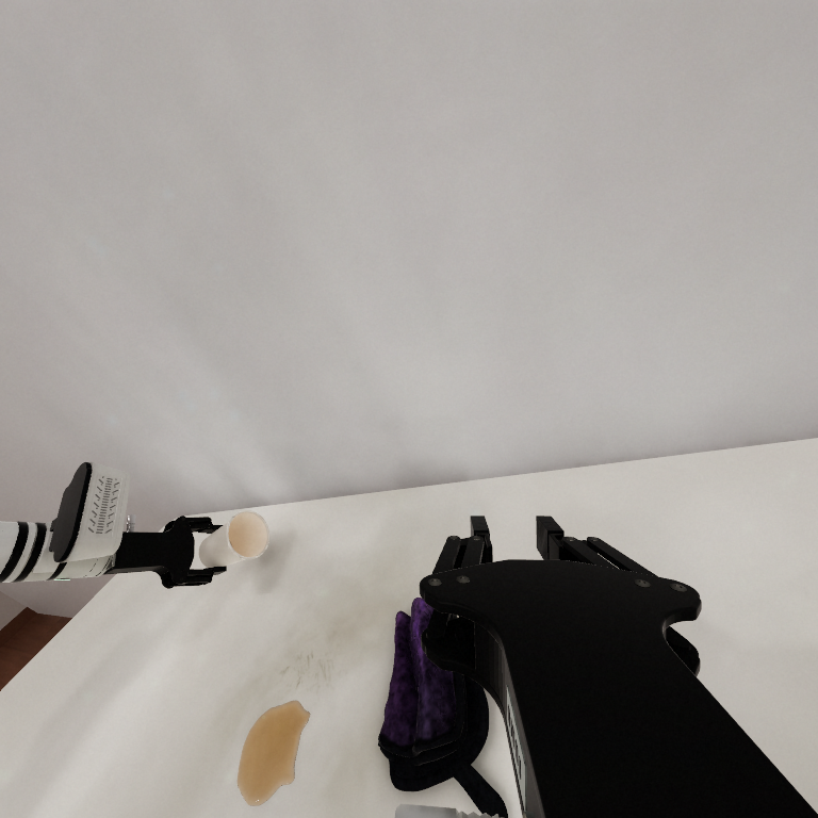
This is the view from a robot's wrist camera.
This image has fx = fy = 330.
[INFO] the spot at pixel [311, 223] L/R of the fingertips: left
[INFO] the spot at pixel [491, 331] depth (from camera) (mm): 380
[INFO] fingertips to the spot at pixel [311, 223] along approach axis (mm): 182
[INFO] the spot at pixel [471, 410] from gripper fingertips (mm): 275
